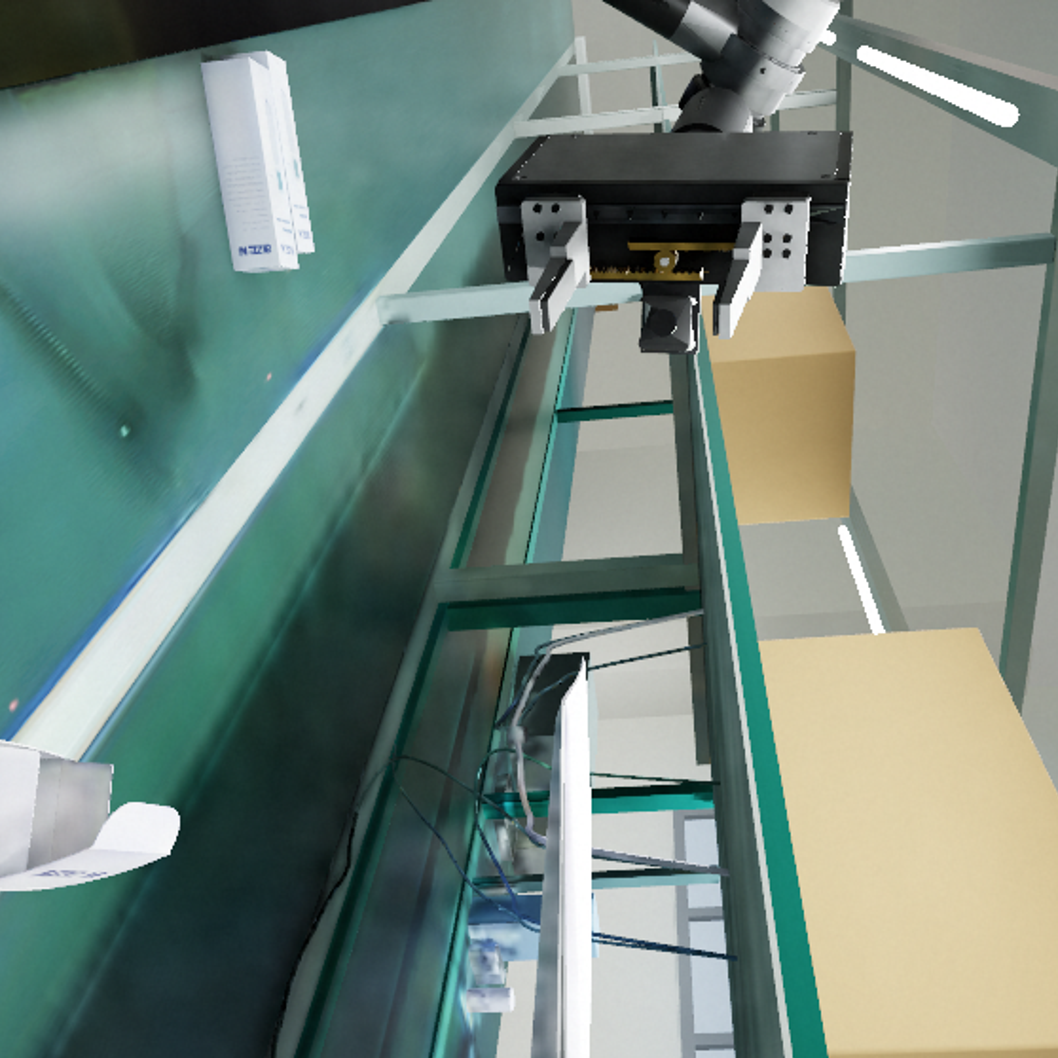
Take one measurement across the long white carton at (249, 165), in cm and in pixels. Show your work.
Physical span ≈ 6.0 cm
Opposite edges: (218, 170), (282, 160)
Apparent span = √((282 - 218)² + (170 - 160)²) = 65 px
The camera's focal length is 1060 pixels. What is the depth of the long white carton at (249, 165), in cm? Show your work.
Distance from the camera = focal length · physical span / apparent span = 1060 · 6.0 / 65 = 97.8 cm
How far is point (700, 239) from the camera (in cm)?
45.8
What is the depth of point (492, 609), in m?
1.685
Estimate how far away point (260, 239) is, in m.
0.965
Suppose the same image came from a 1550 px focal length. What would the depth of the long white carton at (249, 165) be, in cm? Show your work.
Distance from the camera = focal length · physical span / apparent span = 1550 · 6.0 / 65 = 143.1 cm
